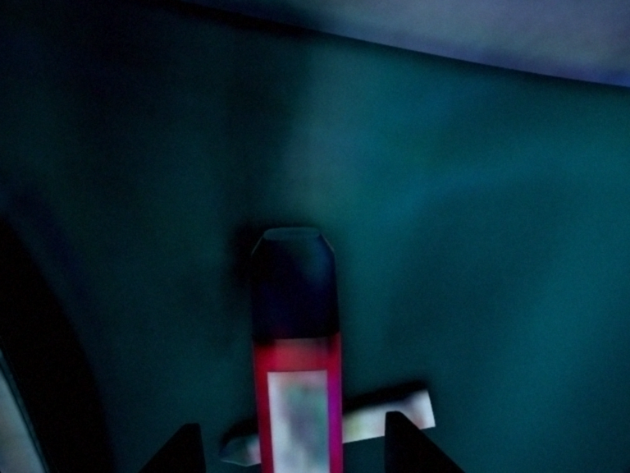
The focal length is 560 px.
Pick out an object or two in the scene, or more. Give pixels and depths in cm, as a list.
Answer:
- red glue tube (305, 404): 12.0 cm

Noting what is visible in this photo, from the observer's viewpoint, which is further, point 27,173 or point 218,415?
point 218,415

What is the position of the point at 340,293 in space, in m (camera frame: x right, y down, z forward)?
(0.006, 0.013, 0.126)

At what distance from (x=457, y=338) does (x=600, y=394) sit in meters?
0.04

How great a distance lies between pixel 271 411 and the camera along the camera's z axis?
12.1cm

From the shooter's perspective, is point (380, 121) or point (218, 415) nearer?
point (380, 121)

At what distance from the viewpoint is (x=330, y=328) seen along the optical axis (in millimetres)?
116

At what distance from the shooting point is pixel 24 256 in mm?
118

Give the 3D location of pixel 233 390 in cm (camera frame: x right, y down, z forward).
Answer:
(-2.0, 3.7, 13.5)

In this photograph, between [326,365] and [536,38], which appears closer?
[536,38]

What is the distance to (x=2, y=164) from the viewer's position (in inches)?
4.34

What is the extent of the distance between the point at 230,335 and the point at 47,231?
0.147 ft

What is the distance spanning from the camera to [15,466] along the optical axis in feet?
0.45

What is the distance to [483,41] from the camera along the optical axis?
94 millimetres

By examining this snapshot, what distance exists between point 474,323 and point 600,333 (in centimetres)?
3.1

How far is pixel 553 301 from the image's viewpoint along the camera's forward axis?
0.13 metres

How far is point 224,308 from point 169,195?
0.094 feet

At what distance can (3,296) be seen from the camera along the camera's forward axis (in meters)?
0.12
